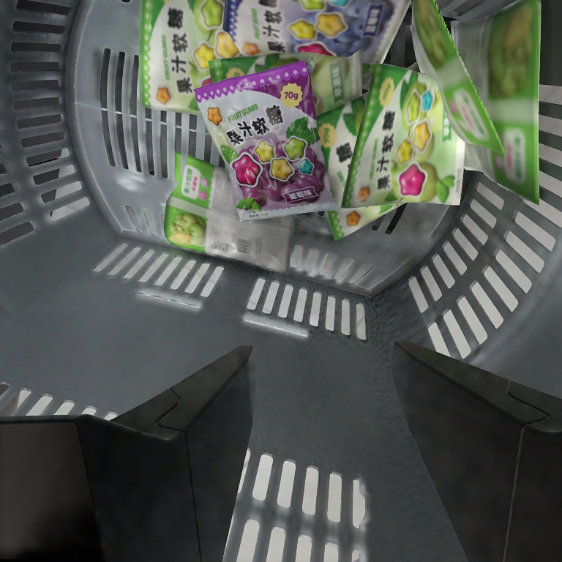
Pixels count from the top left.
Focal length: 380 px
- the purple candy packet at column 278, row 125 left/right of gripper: left
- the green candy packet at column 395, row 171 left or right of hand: right
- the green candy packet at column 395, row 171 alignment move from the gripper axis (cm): 7.9 to the right / 5.5 up
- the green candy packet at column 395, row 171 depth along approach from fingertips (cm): 24.0
